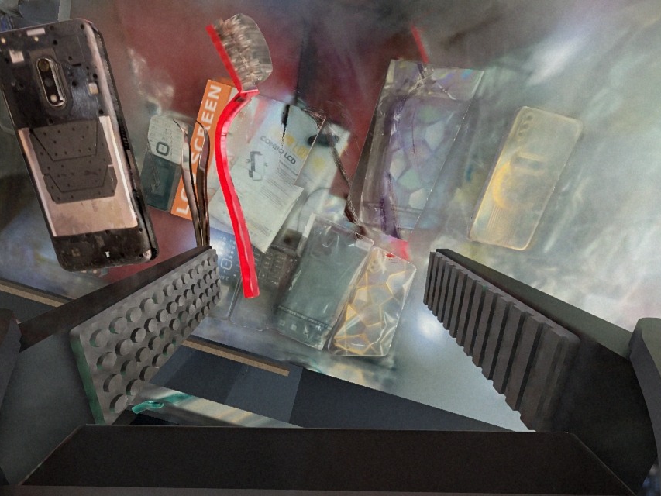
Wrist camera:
How far away from the viewer does the curved metal tweezers at (202,221) sit?
Answer:
16.4 cm.
What's the camera's distance to the spot at (85,75)?
Answer:
14.4 cm.
Looking at this photo, is the red brush at (243,46) or the spot at (601,401) farther from where the picture was taken?
Answer:
The red brush at (243,46).
